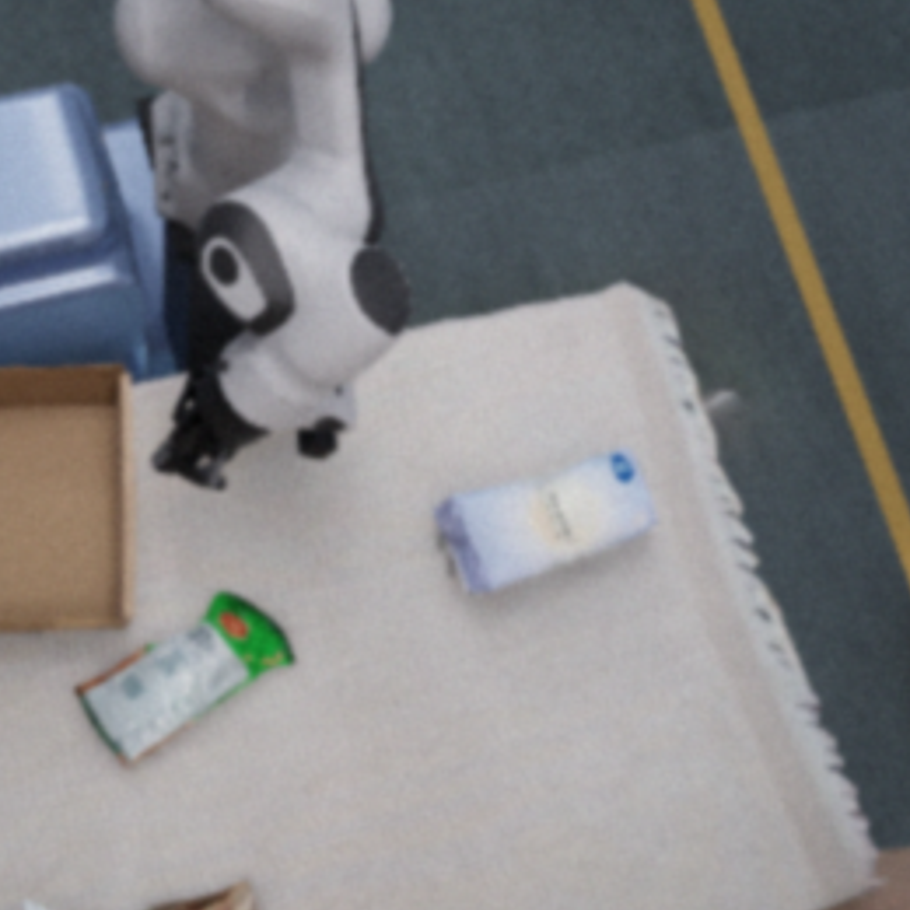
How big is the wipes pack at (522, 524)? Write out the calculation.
True size: about 21.5 cm
Endpoints: (451, 550), (643, 481)
Apparent size = sqrt((643 - 451)^2 + (550 - 481)^2) = 204 px
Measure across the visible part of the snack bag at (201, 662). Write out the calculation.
True size: about 20.7 cm
Endpoints: (95, 729), (270, 619)
Apparent size = sqrt((270 - 95)^2 + (729 - 619)^2) = 207 px
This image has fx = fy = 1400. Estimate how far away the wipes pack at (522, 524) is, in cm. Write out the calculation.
Depth = focal length * true size / apparent size = 1400 * 21.5 / 204 = 147.5 cm
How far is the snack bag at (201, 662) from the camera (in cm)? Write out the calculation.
Depth = focal length * true size / apparent size = 1400 * 20.7 / 207 = 140.0 cm
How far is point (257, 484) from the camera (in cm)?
152.0
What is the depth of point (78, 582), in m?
1.452
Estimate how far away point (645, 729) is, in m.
1.486
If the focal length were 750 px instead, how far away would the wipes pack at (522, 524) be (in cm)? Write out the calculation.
Depth = focal length * true size / apparent size = 750 * 21.5 / 204 = 79.0 cm
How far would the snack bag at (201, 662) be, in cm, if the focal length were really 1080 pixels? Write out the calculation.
Depth = focal length * true size / apparent size = 1080 * 20.7 / 207 = 108.0 cm
